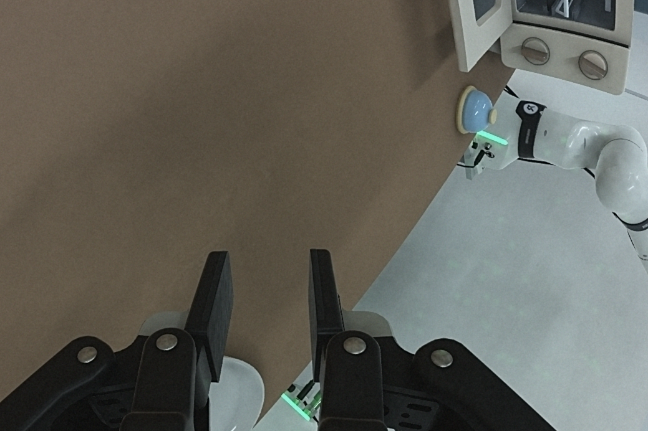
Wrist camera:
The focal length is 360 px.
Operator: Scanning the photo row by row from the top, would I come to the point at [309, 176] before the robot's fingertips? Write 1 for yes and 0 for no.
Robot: 1.
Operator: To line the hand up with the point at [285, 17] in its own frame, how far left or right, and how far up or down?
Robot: Right: 0.4 centimeters / up: 9.2 centimeters.
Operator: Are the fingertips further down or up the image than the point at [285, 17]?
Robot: Down.
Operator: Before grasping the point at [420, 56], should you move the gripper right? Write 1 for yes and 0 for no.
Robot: 1
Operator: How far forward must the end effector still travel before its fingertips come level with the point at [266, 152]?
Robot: ~13.4 centimeters.
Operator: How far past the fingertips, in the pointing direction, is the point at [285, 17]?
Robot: ~14.5 centimeters.
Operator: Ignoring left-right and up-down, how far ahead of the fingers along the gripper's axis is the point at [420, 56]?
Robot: ~25.8 centimeters.
